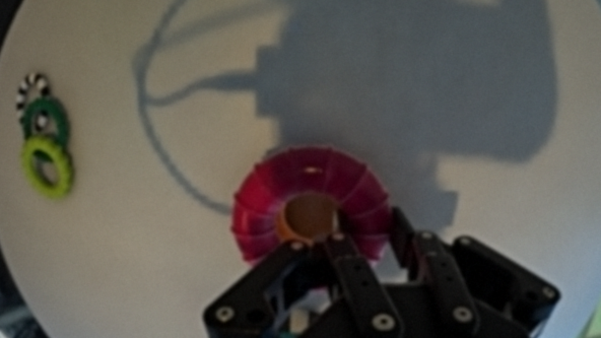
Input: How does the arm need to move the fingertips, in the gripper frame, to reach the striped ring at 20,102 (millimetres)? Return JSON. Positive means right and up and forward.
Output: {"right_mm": -322, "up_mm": 107, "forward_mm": 30}
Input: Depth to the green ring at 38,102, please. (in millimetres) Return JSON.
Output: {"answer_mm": 154}
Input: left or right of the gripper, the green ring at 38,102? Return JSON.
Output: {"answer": "left"}
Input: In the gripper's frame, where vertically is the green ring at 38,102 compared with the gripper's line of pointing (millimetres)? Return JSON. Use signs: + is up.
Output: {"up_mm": 98}
